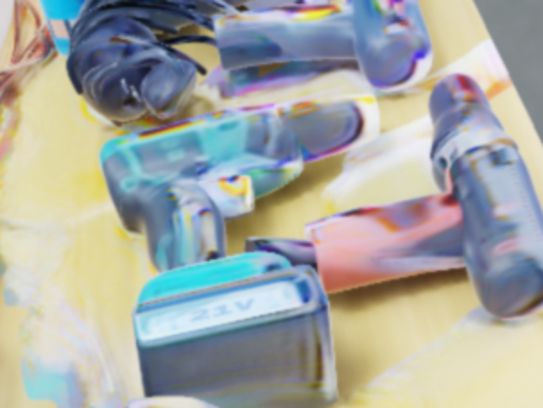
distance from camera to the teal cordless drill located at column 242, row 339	0.514 meters
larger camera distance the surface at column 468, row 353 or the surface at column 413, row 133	The surface at column 413, row 133
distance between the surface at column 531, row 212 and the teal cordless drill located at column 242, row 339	0.179 meters
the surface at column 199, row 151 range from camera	0.651 meters
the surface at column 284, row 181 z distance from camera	0.668 meters
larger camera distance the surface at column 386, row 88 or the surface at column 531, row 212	The surface at column 386, row 88
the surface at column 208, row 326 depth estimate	0.511 meters
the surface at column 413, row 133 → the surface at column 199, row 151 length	0.153 meters
